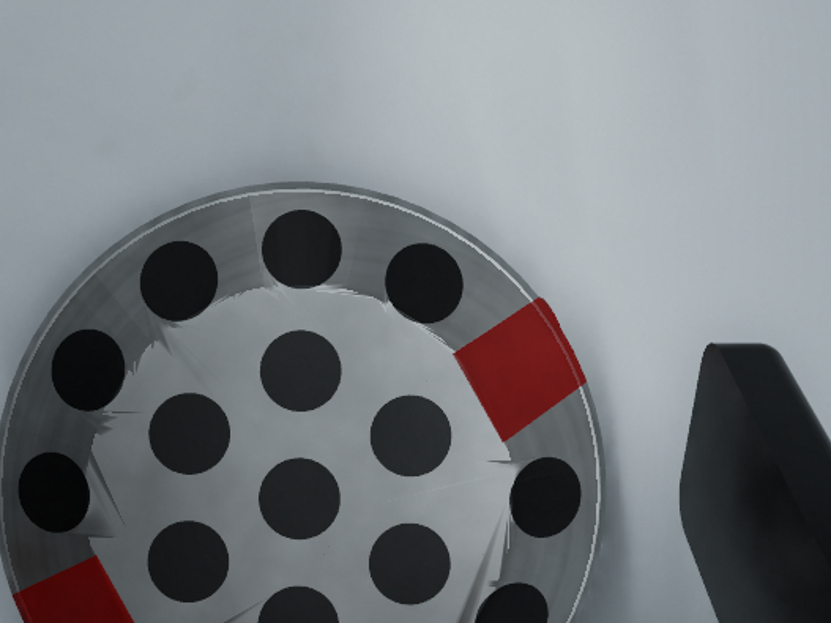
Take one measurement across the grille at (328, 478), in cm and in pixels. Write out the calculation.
Physical span ~ 6.2 cm
Endpoints: (9, 585), (589, 392)
Span in the image = sqrt((589 - 9)**2 + (585 - 392)**2) = 611 px
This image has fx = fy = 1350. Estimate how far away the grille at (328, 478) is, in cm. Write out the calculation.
Depth = focal length * physical span / span in the image = 1350 * 6.2 / 611 = 13.7 cm
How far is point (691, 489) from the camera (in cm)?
13.2
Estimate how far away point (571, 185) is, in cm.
16.7
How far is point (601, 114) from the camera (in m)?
0.167
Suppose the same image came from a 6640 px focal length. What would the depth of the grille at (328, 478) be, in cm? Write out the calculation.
Depth = focal length * physical span / span in the image = 6640 * 6.2 / 611 = 67.4 cm
